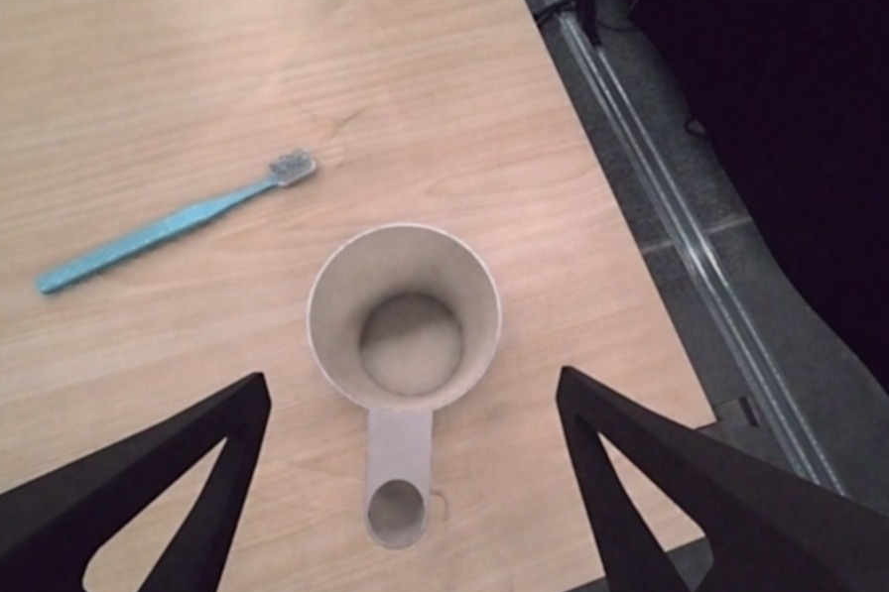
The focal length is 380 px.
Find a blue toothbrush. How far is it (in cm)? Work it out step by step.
Pixel: (66, 276)
Opposite edges: (35, 285), (310, 158)
Span in the image = sqrt((310 - 35)^2 + (285 - 158)^2) = 303 px
True span: about 18.4 cm
Depth = focal length * true span / span in the image = 380 * 18.4 / 303 = 23.1 cm
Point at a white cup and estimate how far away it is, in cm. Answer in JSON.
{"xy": [396, 320], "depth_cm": 23.7}
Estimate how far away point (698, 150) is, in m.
1.01
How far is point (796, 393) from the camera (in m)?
0.86
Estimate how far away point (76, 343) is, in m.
0.23
